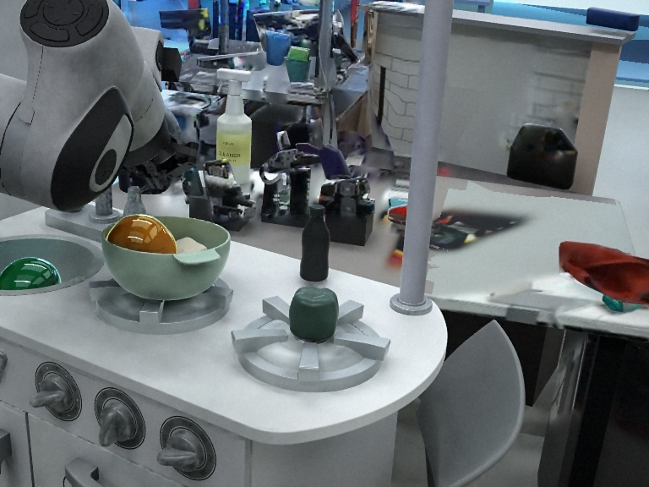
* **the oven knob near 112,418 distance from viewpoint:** 70.5 centimetres
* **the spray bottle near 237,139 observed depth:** 191.0 centimetres
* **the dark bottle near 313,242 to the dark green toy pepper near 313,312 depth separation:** 15.6 centimetres
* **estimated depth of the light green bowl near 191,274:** 74.3 centimetres
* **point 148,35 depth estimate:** 81.8 centimetres
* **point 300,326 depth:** 71.8 centimetres
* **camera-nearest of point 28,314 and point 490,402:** Point 28,314
